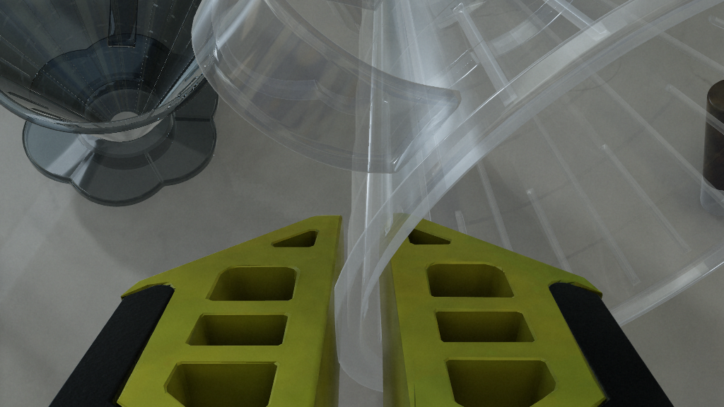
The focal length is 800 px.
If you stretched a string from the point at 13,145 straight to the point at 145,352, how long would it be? 350 mm.
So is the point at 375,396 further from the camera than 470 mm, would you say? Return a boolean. False
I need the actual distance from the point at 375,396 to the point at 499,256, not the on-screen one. 270 mm.
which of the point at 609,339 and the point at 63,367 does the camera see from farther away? The point at 63,367.
